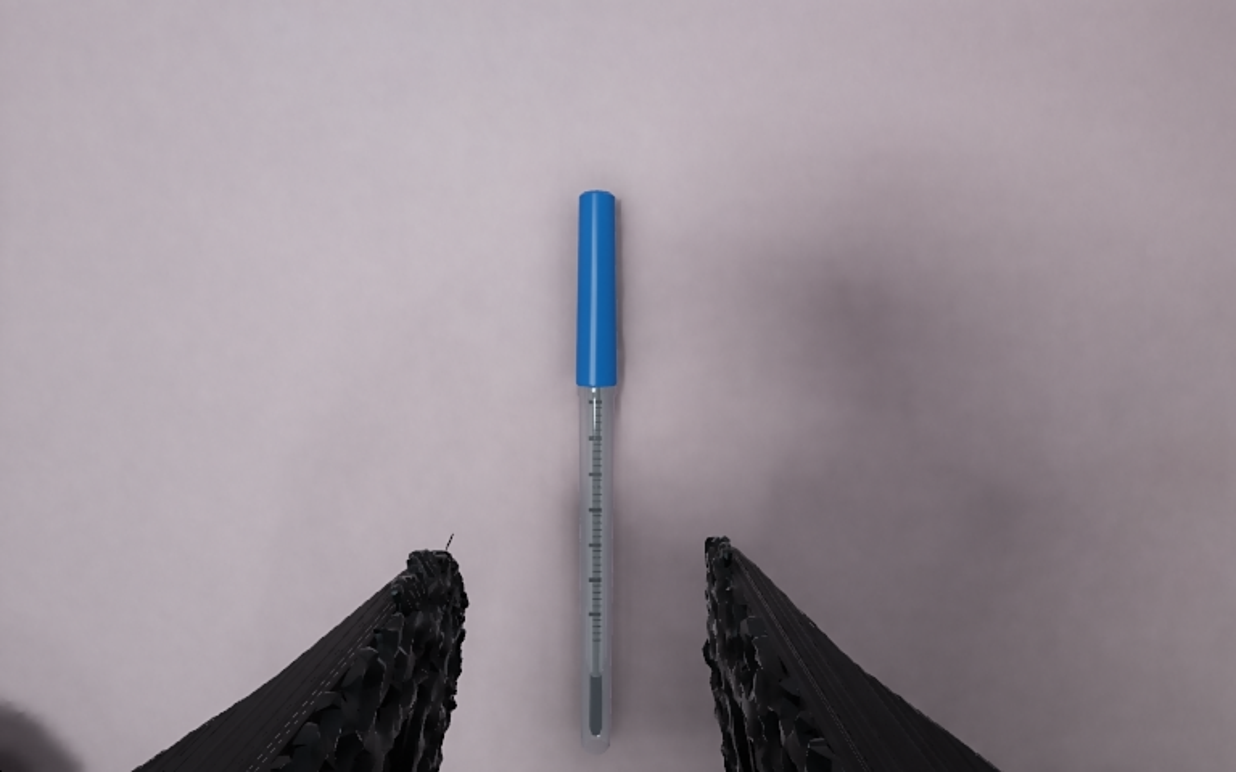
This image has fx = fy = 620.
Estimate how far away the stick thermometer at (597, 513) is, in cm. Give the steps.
Physical span ≈ 12.5 cm
Endpoints: (597, 189), (597, 754)
Apparent span = 754 - 189 = 565 px
Distance = focal length × physical span / apparent span = 620 × 12.5 / 565 = 13.7 cm
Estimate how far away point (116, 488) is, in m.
0.143
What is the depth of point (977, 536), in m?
0.145
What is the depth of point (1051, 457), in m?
0.142
